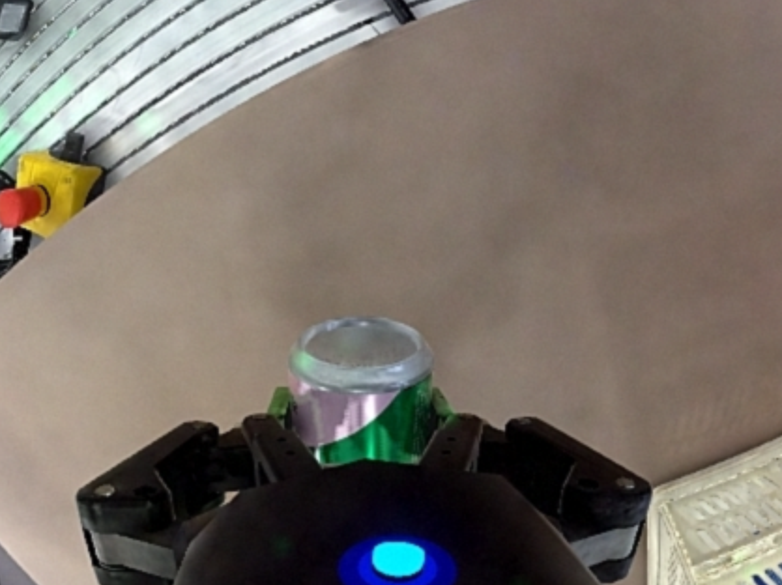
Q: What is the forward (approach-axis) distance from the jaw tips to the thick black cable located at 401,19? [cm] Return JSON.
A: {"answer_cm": 14.8}
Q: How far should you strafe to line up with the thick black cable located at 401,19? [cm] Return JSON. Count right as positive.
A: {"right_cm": 3.5}
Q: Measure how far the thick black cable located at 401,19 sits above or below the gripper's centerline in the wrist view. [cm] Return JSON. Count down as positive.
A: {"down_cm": -24.4}
